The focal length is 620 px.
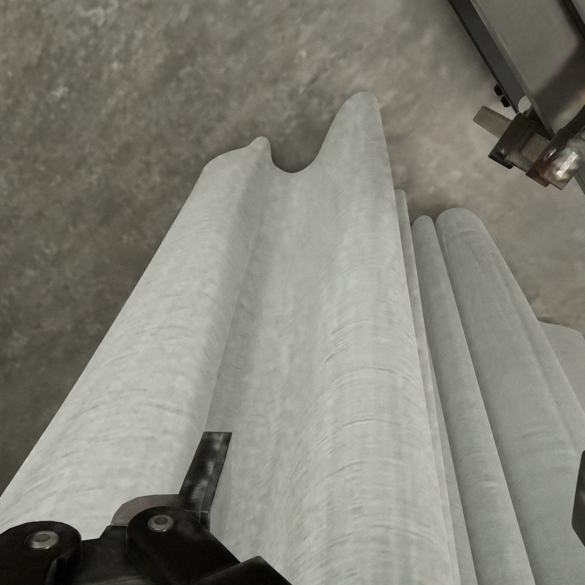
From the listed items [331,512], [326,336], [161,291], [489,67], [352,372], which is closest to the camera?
[331,512]

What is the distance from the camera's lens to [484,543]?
0.520 metres

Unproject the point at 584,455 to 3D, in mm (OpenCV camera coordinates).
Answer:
(70, 39, 150)

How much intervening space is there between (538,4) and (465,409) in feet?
1.373

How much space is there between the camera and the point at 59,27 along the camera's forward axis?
1.245 metres

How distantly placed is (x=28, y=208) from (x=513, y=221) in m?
1.064

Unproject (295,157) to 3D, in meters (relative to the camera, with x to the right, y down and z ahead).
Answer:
(0.005, -0.284, 1.311)

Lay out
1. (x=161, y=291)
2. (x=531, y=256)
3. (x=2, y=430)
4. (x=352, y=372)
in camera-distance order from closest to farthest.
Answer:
(x=352, y=372) < (x=161, y=291) < (x=531, y=256) < (x=2, y=430)

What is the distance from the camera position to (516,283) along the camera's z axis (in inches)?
38.99

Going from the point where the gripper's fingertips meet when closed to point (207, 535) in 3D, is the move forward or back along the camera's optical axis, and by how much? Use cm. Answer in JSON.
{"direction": "back", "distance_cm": 6.1}

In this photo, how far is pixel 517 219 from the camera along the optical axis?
1.328 m

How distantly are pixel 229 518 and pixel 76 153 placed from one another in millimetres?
1087

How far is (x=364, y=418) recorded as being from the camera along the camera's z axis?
340 millimetres

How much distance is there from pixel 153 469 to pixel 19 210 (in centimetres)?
122.5

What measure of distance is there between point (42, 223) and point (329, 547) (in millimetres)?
1301

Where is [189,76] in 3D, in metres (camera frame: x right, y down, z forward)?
(-0.209, -0.436, 1.264)

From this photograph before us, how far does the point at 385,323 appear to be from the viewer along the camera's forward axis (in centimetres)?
42.8

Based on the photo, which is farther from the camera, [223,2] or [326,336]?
[223,2]

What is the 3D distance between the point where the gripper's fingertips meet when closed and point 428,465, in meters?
0.163

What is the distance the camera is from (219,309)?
54.1 cm

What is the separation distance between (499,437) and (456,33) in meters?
0.836

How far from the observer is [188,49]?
1244mm

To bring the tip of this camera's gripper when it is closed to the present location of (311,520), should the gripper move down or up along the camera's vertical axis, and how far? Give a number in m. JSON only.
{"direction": "down", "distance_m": 0.066}

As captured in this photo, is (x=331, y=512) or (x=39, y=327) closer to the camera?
(x=331, y=512)

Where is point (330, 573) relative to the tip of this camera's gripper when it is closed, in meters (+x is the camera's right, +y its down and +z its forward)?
(-0.011, 0.074, 0.094)

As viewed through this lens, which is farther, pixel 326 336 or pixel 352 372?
pixel 326 336

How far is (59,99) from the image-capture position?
1.299 metres
